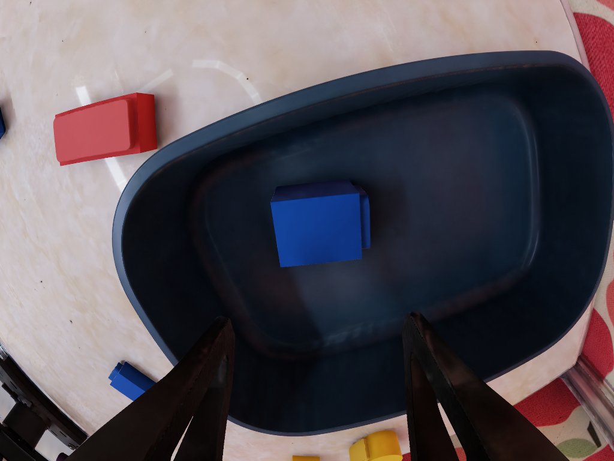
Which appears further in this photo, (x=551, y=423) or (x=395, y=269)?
(x=551, y=423)

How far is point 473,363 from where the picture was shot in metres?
0.141

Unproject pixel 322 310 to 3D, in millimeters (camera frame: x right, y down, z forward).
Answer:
(10, 52, 182)

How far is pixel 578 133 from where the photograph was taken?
0.102 metres

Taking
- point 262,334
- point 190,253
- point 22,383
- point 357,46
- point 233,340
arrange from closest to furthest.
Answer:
1. point 233,340
2. point 357,46
3. point 190,253
4. point 262,334
5. point 22,383

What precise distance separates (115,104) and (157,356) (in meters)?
0.193

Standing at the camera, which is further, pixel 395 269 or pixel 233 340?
pixel 395 269

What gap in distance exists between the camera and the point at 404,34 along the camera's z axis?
126 millimetres

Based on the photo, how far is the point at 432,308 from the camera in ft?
0.601

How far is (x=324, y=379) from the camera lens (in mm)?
170

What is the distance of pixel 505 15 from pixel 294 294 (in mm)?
228

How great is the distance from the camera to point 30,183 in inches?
5.84

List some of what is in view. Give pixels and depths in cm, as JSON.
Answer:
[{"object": "blue toy brick", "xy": [321, 209], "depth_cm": 12.5}, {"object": "red toy brick", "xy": [114, 129], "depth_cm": 11.8}]

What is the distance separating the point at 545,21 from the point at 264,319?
0.949 ft

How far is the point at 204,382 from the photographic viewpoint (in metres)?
0.071

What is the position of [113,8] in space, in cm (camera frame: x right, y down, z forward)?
(-11.9, -13.6, 11.2)

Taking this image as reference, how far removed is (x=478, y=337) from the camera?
6.12 inches

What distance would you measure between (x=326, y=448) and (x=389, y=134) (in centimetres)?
31.5
